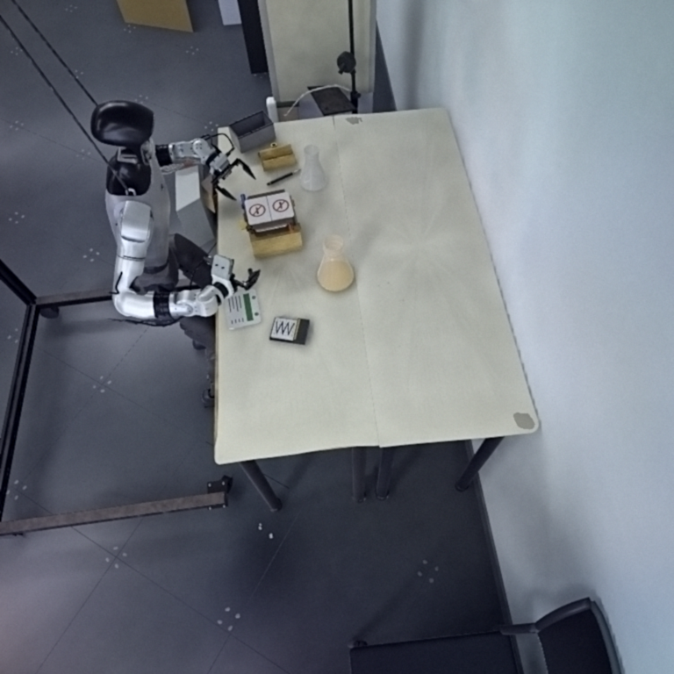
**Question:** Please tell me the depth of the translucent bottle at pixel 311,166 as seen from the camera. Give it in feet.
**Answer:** 5.4 ft

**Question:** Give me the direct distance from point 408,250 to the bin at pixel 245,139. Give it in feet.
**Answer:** 2.2 ft

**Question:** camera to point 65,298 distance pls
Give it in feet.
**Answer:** 7.7 ft

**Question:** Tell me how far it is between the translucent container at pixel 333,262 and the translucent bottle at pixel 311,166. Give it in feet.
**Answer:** 1.3 ft

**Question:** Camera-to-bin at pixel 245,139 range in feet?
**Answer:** 5.8 ft

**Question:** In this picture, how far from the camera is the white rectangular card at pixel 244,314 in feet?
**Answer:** 5.0 ft

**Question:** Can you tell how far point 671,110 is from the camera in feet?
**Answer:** 2.4 ft

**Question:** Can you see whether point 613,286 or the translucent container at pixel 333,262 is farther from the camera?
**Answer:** the translucent container at pixel 333,262

